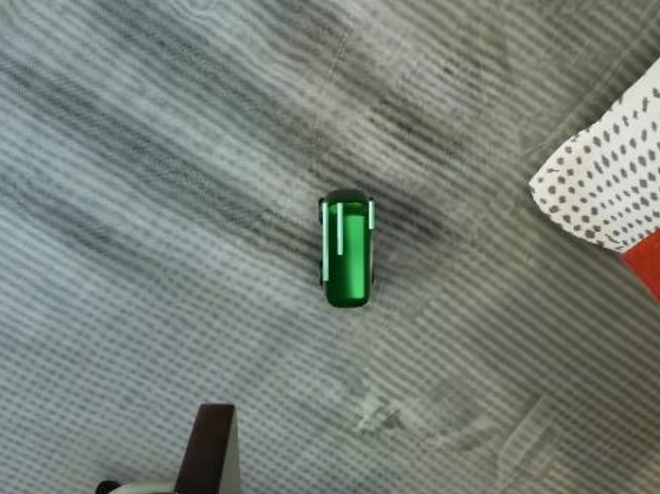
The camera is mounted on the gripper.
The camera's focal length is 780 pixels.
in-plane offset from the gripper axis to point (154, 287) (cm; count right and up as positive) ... -11, -4
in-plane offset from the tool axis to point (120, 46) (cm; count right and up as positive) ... -12, 8
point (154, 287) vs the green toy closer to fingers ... green toy
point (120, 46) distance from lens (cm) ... 37
